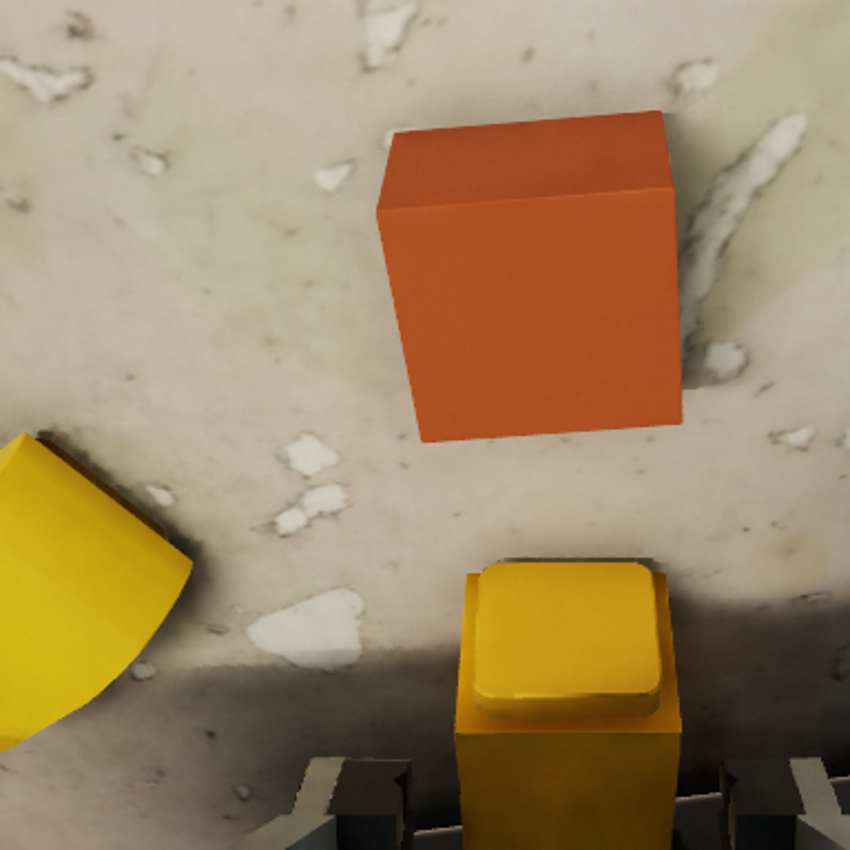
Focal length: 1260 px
How wide does the hand have to open to take the orange toy brick near column 567, row 213?
A: 3.2 cm B: 2.1 cm
A: 3.2 cm

How far away does the orange toy brick near column 567, row 213 sit from the point where this was shot?
A: 13.2 cm B: 7.5 cm C: 23.3 cm
A: 13.2 cm

Compute the depth of the yellow toy brick near column 574, row 722 in camera coordinates.
A: 50.0 cm B: 29.6 cm C: 17.5 cm
C: 17.5 cm

